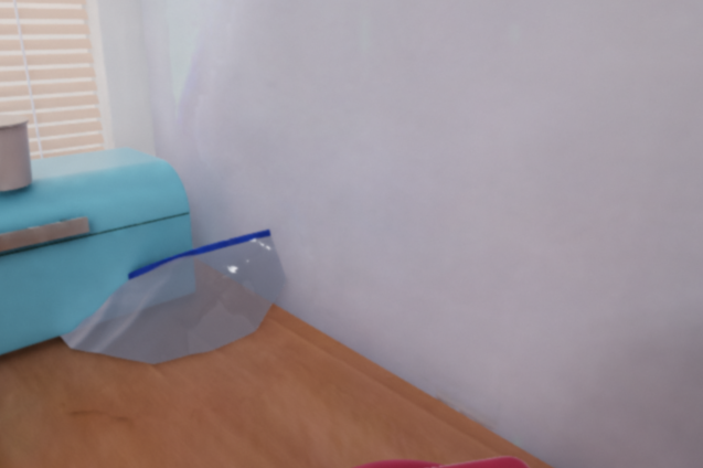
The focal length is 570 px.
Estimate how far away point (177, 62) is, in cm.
79.5
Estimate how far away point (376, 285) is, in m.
0.59
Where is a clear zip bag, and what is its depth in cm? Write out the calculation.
Position in the image: (151, 325)
Edge pixels: (67, 344), (284, 272)
Size in pixels = √((284 − 67)² + (344 − 272)²) = 229 px
Physical size ≈ 26.3 cm
Distance = focal length × physical size / size in pixels = 570 × 26.3 / 229 = 65.5 cm
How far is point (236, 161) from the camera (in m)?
0.74
